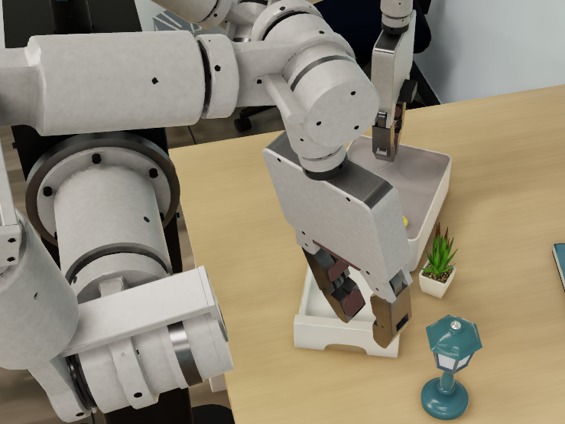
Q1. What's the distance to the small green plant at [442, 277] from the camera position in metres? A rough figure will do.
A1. 1.7

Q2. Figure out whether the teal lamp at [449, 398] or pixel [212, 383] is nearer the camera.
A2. teal lamp at [449, 398]

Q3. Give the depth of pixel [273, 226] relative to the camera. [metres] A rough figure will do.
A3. 1.8

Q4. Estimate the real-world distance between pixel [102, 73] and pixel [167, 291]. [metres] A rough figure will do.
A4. 0.3

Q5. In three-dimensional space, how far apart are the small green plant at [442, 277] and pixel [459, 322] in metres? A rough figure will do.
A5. 0.3

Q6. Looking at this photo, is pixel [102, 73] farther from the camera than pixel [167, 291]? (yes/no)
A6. No.

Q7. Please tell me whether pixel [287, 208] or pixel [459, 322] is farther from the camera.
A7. pixel [459, 322]

